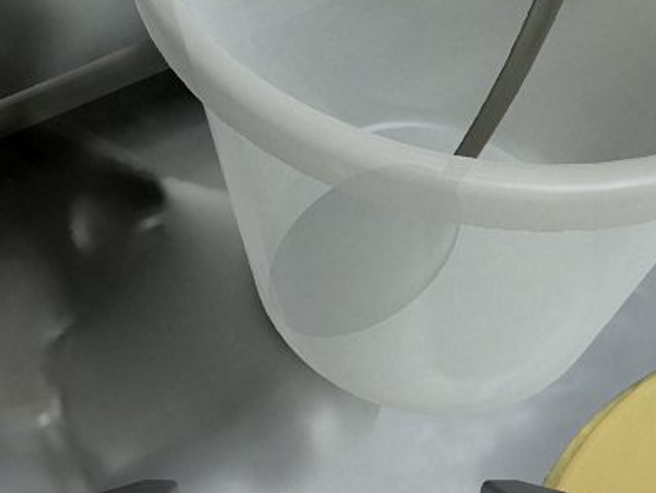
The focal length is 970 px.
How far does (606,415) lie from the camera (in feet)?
0.698

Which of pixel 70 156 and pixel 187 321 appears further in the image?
pixel 70 156

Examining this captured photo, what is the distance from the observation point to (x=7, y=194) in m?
0.254

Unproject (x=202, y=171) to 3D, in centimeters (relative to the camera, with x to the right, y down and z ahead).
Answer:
(-3.4, -2.0, 26.0)

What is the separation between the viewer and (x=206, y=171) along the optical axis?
0.260m

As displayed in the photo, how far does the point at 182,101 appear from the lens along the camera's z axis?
27.2 centimetres

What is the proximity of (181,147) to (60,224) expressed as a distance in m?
0.039

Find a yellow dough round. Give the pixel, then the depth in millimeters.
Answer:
(578, 442), 212 millimeters

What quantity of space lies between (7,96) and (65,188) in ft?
0.091

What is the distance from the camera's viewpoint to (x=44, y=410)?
0.223 meters

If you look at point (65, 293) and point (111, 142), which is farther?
point (111, 142)

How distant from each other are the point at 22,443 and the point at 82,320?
0.109ft

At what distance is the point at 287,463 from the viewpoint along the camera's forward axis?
21.9 cm

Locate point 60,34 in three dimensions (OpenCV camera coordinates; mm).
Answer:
(-65, -52, 235)

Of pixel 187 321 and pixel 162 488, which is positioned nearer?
pixel 162 488

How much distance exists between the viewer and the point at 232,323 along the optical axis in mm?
236

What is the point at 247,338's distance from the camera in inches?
9.23

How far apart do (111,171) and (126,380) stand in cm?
6.1
